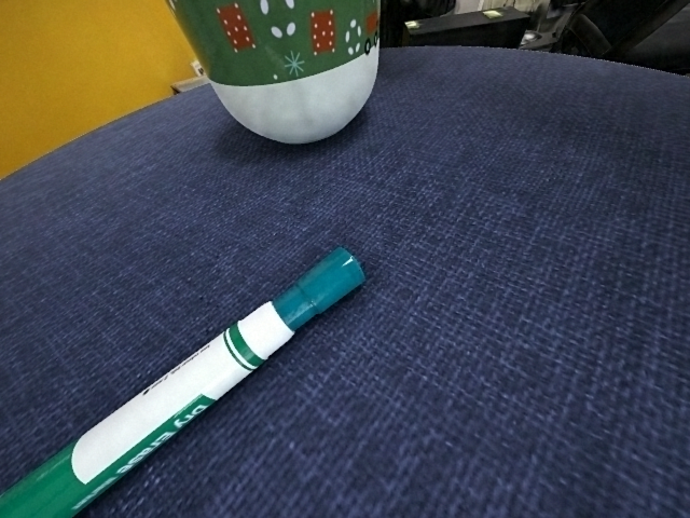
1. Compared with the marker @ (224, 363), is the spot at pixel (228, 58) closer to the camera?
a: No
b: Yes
a: No
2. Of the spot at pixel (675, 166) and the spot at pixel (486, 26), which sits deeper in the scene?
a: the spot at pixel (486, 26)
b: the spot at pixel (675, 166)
a: the spot at pixel (486, 26)
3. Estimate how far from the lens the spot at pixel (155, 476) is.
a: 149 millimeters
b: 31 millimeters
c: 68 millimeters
c: 68 millimeters
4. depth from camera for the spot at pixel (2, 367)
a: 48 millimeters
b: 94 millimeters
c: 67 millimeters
b: 94 millimeters
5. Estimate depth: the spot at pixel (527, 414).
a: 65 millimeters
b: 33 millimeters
a: 65 millimeters
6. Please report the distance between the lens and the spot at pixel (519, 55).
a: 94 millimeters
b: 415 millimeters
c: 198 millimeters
c: 198 millimeters
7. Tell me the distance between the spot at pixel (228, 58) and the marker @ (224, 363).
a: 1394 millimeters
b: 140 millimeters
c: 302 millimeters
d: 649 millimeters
b: 140 millimeters
